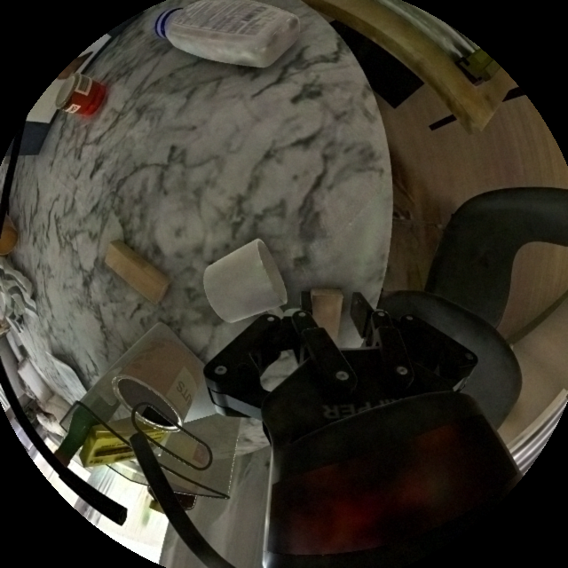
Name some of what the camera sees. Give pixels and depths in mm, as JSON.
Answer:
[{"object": "wooden block", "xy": [128, 263], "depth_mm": 159}, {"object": "bottle", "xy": [246, 51], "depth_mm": 83}, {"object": "white plastic scoop", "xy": [244, 293], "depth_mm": 130}]

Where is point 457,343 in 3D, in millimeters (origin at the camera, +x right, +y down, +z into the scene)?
(95, 33, 86)

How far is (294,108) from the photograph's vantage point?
0.13m

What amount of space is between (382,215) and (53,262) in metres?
0.42

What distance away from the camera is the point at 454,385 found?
6.9cm

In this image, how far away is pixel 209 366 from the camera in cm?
7.9

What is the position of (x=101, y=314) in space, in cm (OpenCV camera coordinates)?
(-23.5, 3.9, 20.0)

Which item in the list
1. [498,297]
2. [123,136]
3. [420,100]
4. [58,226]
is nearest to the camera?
[123,136]

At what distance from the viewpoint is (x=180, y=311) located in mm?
190

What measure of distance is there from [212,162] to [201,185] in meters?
0.02

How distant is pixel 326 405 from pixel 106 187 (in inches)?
10.09

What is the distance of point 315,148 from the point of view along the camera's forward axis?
0.14 metres

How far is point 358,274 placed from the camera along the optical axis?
17.1 centimetres

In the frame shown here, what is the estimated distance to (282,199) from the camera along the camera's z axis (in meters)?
0.15

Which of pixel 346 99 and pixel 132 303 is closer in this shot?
pixel 346 99

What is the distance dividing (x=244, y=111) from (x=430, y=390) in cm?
21.3

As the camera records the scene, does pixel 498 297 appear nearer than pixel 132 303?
No

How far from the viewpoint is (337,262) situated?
168mm
